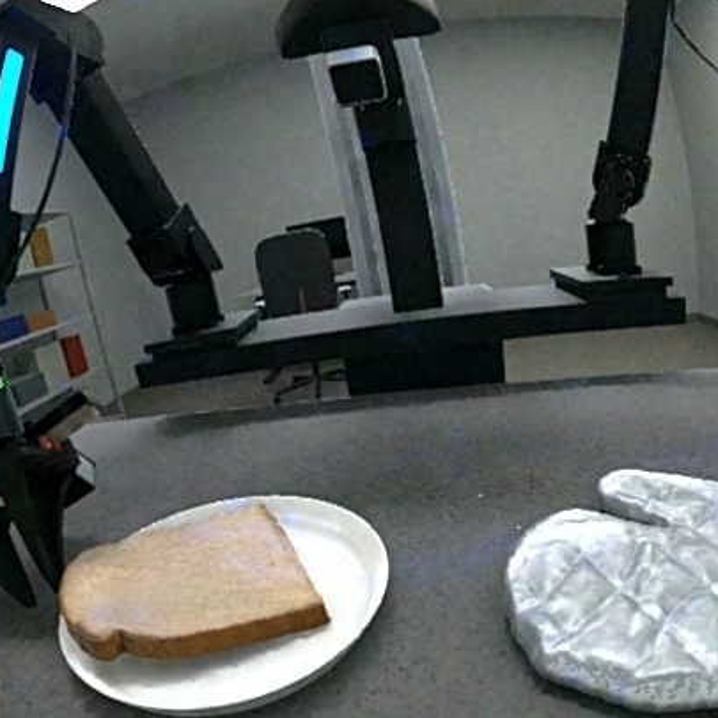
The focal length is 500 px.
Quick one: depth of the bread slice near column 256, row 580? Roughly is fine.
around 24 cm
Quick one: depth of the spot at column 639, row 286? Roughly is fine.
around 51 cm
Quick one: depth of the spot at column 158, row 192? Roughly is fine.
around 49 cm
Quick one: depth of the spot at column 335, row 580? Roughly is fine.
around 26 cm
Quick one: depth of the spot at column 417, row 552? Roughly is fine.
around 29 cm
